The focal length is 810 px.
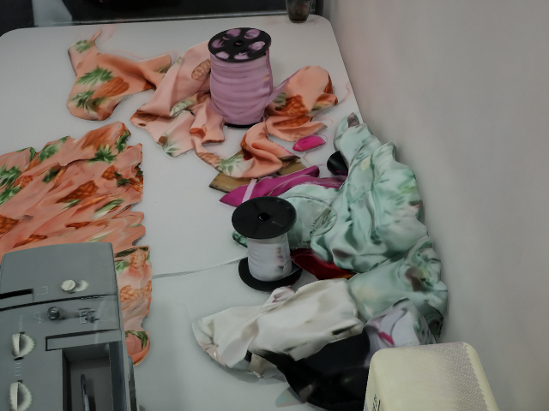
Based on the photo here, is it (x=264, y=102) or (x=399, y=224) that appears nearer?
(x=399, y=224)

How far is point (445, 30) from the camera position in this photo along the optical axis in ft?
3.37

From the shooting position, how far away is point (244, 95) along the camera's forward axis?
57.96 inches

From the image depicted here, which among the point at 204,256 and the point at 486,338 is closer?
the point at 486,338

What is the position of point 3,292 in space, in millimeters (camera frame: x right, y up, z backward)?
(-267, -86, -802)

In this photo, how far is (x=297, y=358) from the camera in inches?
42.20

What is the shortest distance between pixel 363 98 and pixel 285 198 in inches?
15.13

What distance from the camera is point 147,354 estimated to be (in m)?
1.12

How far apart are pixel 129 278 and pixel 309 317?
297 mm

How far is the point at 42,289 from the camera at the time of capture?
2.635 ft

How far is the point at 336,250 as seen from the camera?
3.860 feet

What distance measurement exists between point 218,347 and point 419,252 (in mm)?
306

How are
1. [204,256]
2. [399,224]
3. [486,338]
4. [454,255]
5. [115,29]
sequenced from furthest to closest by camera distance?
1. [115,29]
2. [204,256]
3. [399,224]
4. [454,255]
5. [486,338]

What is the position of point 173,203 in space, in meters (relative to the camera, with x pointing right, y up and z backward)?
(-0.168, 0.004, -1.360)

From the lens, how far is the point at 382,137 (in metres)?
1.41

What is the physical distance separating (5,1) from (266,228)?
39.91 inches

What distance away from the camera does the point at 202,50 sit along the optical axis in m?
1.57
